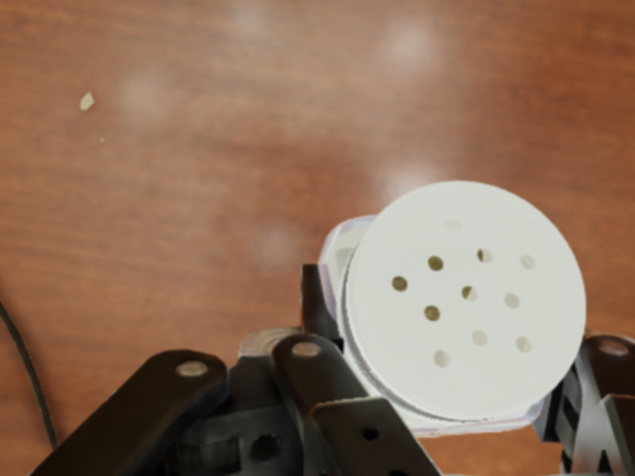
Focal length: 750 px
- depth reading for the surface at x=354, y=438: 9.5 cm
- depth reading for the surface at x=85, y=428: 10.2 cm
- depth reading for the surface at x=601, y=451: 10.6 cm
